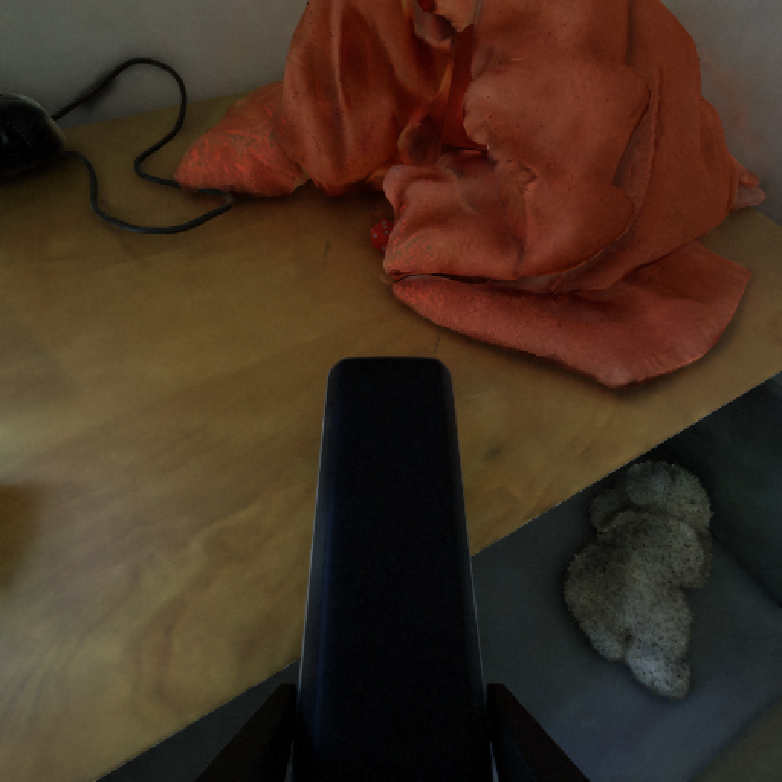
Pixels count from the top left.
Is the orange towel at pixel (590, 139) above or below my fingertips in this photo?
above

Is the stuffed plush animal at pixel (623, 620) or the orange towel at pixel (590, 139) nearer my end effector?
orange towel

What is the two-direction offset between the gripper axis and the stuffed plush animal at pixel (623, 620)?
19.8 cm to the right; 12.4 cm down

